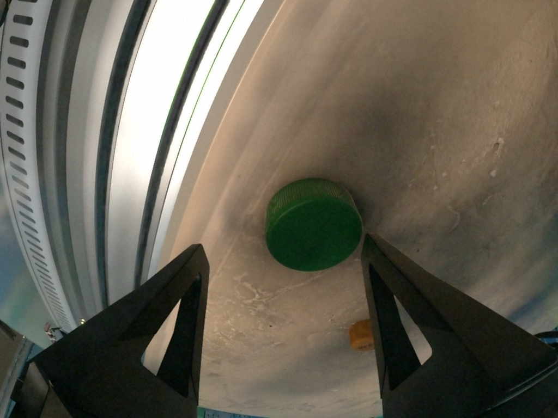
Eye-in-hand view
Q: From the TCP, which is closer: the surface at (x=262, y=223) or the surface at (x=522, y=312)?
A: The surface at (x=262, y=223)
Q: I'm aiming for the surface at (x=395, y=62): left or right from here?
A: Right
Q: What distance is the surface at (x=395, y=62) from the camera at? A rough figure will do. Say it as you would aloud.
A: Seven centimetres
